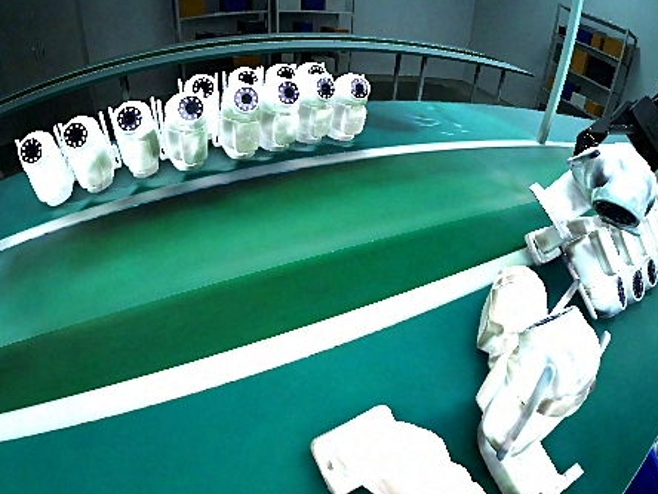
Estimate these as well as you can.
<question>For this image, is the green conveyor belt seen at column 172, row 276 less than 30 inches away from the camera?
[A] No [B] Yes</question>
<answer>[B] Yes</answer>
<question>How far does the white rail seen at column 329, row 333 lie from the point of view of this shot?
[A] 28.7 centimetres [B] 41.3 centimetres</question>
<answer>[B] 41.3 centimetres</answer>
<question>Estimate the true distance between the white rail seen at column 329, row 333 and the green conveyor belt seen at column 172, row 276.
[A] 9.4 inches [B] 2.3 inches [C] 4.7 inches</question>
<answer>[A] 9.4 inches</answer>
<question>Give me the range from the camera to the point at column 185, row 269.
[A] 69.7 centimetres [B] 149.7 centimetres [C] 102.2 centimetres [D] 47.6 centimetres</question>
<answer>[D] 47.6 centimetres</answer>
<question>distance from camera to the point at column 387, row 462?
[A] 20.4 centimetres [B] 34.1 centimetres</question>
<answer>[A] 20.4 centimetres</answer>
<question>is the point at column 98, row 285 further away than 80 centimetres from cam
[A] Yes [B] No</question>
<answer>[B] No</answer>
